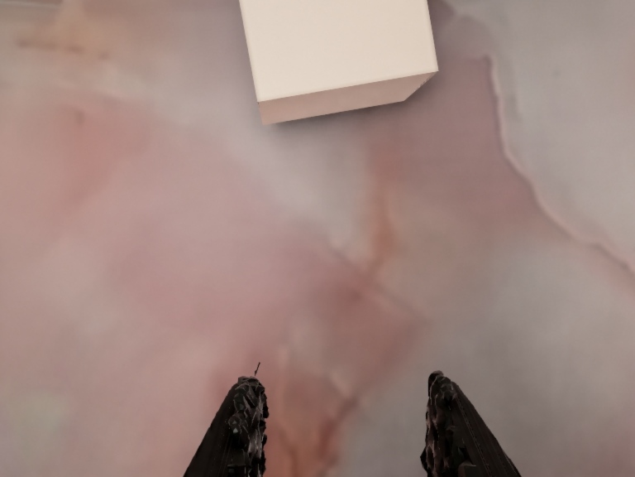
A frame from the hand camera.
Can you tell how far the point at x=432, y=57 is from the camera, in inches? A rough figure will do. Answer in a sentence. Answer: I'd say 6 in.
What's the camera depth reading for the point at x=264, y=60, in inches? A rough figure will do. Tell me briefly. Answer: Approximately 5 in.
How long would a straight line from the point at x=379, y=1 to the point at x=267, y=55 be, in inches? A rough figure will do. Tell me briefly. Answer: 1 in or so.
